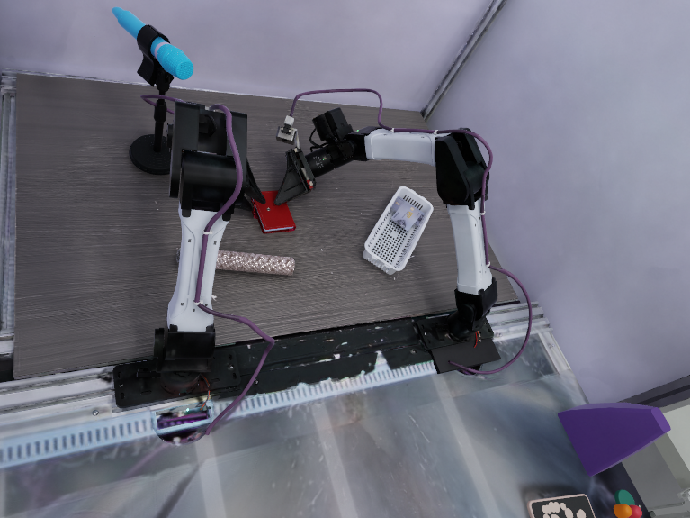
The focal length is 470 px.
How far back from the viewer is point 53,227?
87.4cm

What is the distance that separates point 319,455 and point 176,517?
9.64 inches

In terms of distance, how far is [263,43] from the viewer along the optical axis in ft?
3.948

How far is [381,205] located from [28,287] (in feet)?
2.603

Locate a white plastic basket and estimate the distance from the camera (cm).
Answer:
[375, 261], 109.7 cm

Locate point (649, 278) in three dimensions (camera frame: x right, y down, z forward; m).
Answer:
(0.649, 0.042, 1.007)

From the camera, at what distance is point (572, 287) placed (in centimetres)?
116.9

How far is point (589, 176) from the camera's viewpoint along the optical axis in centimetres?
110.8

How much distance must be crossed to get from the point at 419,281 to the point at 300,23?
711 millimetres

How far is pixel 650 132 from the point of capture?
0.983 meters

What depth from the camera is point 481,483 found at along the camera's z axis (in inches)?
35.90

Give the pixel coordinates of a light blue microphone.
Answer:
(177,68)

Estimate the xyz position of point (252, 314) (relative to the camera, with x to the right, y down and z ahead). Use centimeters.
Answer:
(-18.3, 11.0, 92.8)

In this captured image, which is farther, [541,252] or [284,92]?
[284,92]

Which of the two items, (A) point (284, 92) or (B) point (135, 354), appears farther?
(A) point (284, 92)

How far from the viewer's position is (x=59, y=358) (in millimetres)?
759

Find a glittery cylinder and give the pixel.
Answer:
[257,260]

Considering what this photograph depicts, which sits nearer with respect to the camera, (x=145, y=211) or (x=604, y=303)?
(x=145, y=211)

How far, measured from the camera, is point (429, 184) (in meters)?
1.362

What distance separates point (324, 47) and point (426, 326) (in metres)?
0.788

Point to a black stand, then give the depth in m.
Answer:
(157, 154), 1.029 m
